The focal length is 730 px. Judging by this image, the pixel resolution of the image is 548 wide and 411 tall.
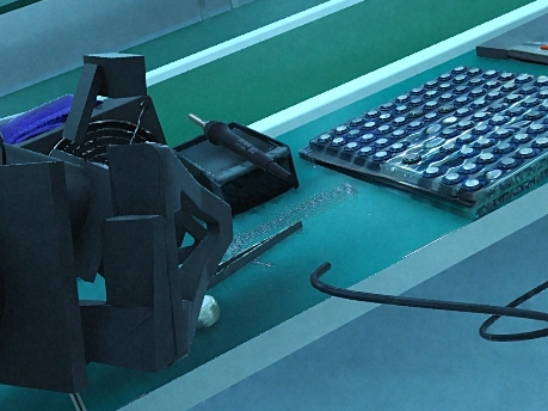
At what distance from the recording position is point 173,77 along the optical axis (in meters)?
1.11

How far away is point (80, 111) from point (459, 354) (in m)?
1.24

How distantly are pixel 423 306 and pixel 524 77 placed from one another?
1.258 ft

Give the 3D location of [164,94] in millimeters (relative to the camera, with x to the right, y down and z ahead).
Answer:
(-156, -157, 1038)

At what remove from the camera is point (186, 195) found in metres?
0.24

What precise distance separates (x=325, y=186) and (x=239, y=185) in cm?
7.6

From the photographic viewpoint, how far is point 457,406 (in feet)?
4.55

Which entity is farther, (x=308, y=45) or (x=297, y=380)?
(x=297, y=380)

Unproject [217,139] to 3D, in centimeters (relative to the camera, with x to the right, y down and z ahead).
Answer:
(-5.1, -6.0, 66.3)

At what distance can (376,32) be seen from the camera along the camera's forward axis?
3.395 feet

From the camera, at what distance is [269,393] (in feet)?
5.09

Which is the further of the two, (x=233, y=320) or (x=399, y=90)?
(x=399, y=90)

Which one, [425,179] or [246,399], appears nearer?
[425,179]

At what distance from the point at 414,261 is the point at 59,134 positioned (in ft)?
0.93

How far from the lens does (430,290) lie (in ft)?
5.70

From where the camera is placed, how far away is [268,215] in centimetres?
61.3

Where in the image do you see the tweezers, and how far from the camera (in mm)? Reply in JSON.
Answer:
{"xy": [238, 259], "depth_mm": 542}

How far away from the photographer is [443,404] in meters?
1.40
